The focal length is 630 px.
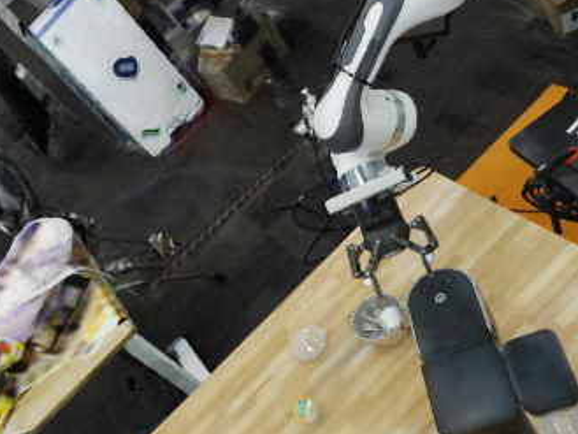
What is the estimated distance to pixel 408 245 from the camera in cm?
104.9

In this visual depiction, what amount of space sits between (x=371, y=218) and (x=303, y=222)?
1848 mm

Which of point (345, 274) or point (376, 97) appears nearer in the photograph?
point (376, 97)

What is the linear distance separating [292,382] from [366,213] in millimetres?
576

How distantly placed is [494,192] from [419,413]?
1403mm

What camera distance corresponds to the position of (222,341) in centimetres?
269.8

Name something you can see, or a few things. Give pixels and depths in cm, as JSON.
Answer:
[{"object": "water tank lid", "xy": [552, 371], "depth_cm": 86.6}]

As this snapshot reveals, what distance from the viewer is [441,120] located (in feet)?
9.36

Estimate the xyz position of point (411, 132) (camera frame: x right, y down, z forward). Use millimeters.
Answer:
(200, -135, 1053)

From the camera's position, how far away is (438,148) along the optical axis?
9.049ft

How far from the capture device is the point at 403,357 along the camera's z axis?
4.438 ft

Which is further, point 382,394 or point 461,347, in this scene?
point 382,394

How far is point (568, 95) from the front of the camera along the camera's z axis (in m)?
1.56

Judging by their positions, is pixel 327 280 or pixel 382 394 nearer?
pixel 382 394

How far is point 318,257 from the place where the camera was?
8.916ft

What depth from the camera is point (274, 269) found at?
2808 mm

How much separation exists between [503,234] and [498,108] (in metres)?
1.45

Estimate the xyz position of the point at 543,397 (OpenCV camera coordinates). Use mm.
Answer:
(348, 249, 849)
